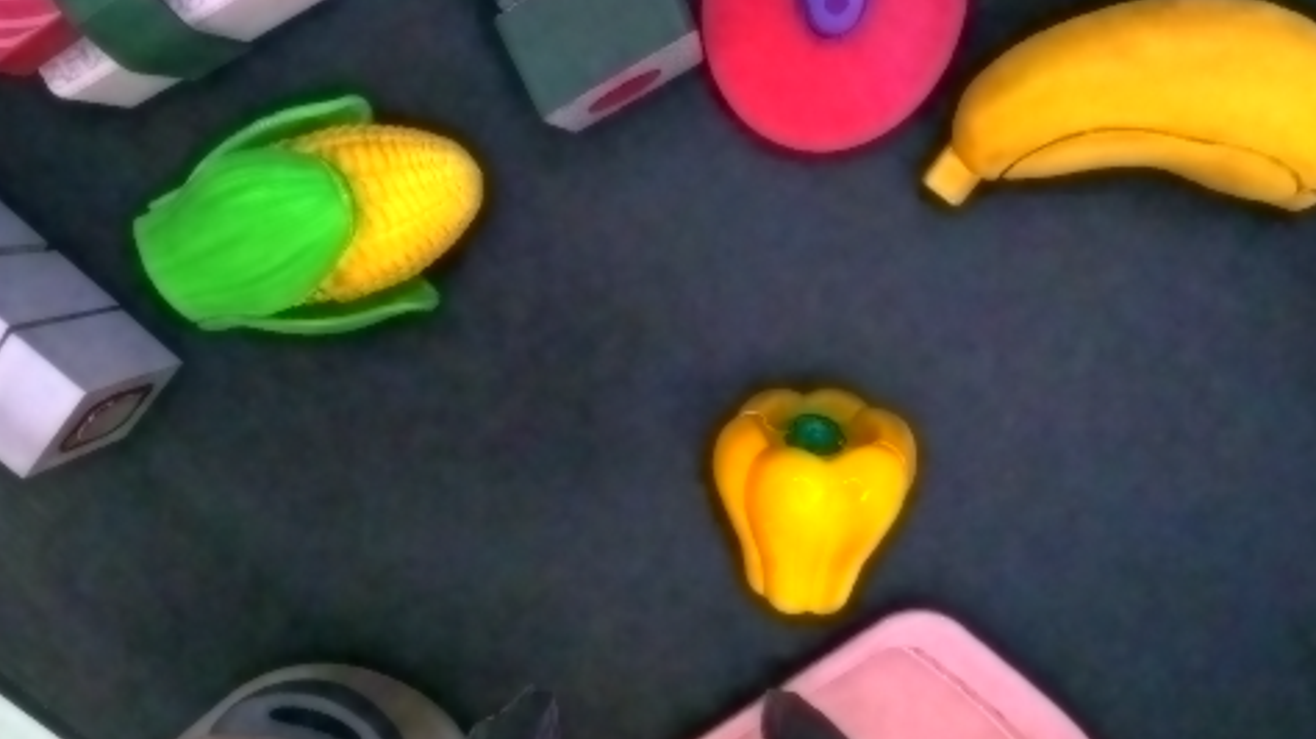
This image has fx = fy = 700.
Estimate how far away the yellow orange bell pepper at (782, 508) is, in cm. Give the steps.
Actual span ≈ 4.3 cm
Opposite edges: (716, 483), (877, 544)
Apparent span = √((877 - 716)² + (544 - 483)²) = 172 px
Distance from the camera = focal length · actual span / apparent span = 700 · 4.3 / 172 = 17.5 cm
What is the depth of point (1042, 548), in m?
0.22
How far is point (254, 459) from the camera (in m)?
0.22
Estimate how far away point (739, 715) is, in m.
0.23
